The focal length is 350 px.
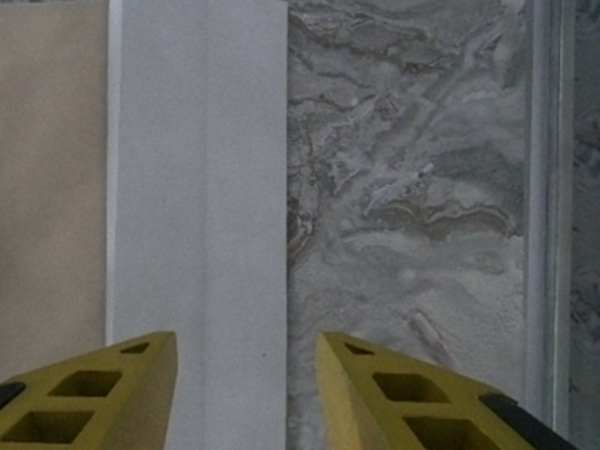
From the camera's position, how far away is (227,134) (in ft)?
0.69

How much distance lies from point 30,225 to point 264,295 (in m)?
0.16

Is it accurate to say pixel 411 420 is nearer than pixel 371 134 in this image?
Yes

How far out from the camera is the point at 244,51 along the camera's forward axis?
0.697 feet

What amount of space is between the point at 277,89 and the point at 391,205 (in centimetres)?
10.5

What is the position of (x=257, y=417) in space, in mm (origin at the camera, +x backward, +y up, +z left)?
(-225, -114, 31)

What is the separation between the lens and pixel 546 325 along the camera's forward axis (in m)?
0.32

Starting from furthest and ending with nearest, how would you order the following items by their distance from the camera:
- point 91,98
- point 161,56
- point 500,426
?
point 91,98 > point 161,56 > point 500,426

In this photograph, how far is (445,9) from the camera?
241 mm

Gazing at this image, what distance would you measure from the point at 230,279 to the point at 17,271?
143mm

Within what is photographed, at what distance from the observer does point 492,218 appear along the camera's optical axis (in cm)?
25.2

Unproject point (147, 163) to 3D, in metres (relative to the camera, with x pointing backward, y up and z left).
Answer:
(-0.179, 0.034, 0.086)

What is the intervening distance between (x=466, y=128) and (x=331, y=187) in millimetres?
94

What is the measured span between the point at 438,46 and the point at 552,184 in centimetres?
15.3

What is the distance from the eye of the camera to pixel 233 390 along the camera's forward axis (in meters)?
0.22

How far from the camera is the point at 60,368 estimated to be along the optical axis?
6.4cm

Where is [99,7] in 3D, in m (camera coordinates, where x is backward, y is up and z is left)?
(-0.205, 0.148, 0.138)

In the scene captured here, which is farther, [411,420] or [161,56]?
[161,56]

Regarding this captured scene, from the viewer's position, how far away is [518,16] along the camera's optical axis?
0.25 metres

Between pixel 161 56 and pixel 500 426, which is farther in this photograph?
pixel 161 56

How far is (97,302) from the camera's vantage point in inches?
8.50

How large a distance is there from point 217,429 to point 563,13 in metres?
0.39

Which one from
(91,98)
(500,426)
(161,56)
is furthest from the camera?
(91,98)
